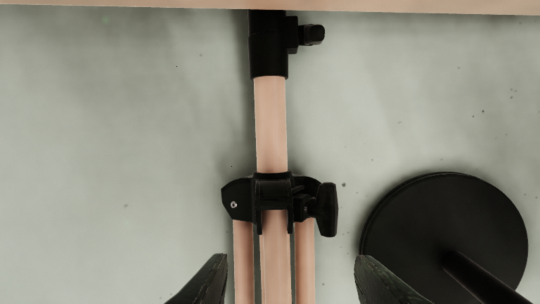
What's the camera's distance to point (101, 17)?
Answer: About 19.3 cm from the camera.
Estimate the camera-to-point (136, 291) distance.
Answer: Looks like 21.7 cm.
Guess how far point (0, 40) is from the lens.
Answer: It's 19.4 cm away.
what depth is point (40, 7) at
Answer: That's 19.2 cm.
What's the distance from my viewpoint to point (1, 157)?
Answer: Roughly 20.4 cm.
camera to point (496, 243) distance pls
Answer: Looks like 19.8 cm.
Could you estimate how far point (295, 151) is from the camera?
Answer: Roughly 20.5 cm.
